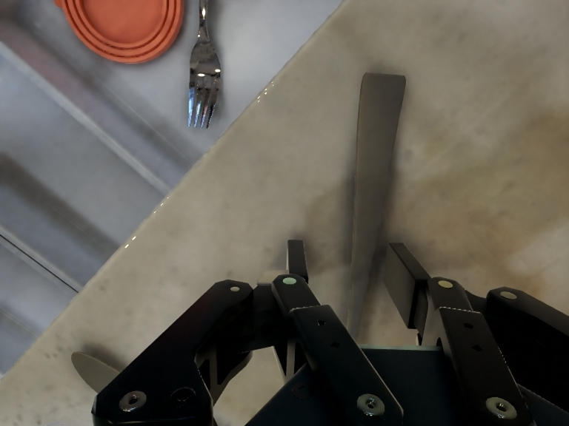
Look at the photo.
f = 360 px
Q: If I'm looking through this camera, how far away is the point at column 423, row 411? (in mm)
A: 76
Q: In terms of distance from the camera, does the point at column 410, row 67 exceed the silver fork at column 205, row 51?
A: No.
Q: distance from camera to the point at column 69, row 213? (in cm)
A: 33
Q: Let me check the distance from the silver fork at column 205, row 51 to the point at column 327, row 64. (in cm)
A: 17
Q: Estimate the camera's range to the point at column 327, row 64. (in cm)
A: 15
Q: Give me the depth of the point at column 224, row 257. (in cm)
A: 17
